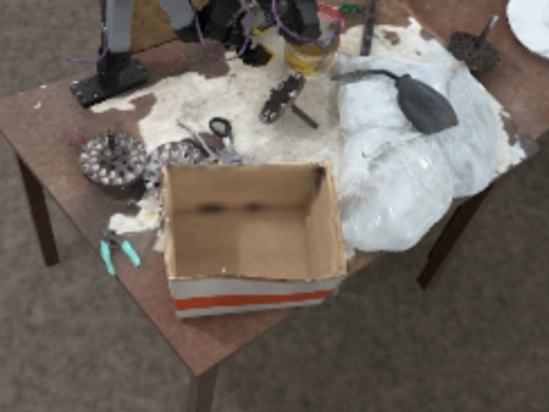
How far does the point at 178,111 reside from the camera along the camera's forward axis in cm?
210.2

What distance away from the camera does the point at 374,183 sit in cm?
192.0

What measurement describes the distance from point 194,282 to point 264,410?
106.5cm

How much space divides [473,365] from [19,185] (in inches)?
66.47

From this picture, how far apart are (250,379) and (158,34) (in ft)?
3.810

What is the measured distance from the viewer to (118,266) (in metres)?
1.860

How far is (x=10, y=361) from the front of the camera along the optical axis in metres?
2.568

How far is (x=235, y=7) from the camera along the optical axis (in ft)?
6.457

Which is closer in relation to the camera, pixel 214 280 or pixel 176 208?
pixel 214 280

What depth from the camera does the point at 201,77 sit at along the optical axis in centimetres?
216.6

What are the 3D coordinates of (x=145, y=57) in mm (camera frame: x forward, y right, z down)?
(2179, -345, -396)

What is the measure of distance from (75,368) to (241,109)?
1045mm

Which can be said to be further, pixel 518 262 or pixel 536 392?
pixel 518 262

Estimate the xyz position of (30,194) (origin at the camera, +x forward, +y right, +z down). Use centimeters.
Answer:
(234.4, -70.5, -3.2)

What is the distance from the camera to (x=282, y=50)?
2.247m

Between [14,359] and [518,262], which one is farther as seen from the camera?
[518,262]

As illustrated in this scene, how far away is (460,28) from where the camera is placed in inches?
95.66
